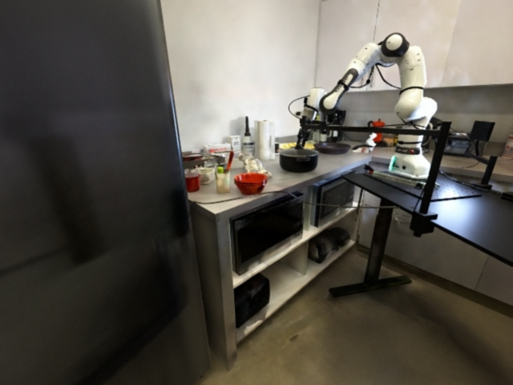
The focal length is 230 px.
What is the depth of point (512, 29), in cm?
139.9
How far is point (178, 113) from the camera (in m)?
1.515
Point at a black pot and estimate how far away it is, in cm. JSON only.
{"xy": [311, 162], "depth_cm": 138.6}
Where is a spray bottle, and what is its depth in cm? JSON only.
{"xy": [245, 143], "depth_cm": 182.4}
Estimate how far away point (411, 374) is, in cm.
120.9
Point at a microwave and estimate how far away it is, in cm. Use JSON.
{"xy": [260, 243], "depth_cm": 122.3}
